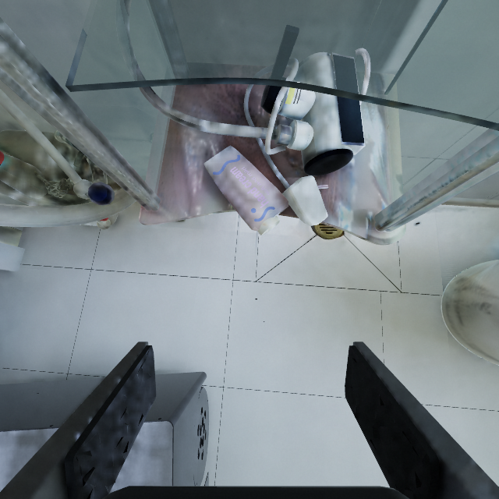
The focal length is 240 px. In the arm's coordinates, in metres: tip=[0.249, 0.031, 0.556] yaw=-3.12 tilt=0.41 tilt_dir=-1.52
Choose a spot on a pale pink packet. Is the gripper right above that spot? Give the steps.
Pale pink packet: pixel (254, 191)
Going straight down, the gripper lands at: (251, 313)
Gap right in the picture ≈ 0.004 m
Gap up in the picture ≈ 0.176 m
Picture right, in the arm's axes = (cos(yaw), sin(yaw)) = (cos(-3.12), sin(-3.12)) = (-1.000, -0.022)
Picture up, in the arm's axes = (-sin(yaw), cos(yaw)) = (0.022, -1.000)
Move = gap right × picture right + gap up × picture up = 0.004 × (-1.000, -0.022) + 0.176 × (0.022, -1.000) = (0.000, -0.176) m
Goal = tip + move = (0.249, 0.031) + (0.000, -0.176) = (0.249, -0.145) m
Length of the move = √(0.000² + (-0.176)²) = 0.176 m
Lined up (within 0.02 m)? 0.176 ≥ 0.02, so no
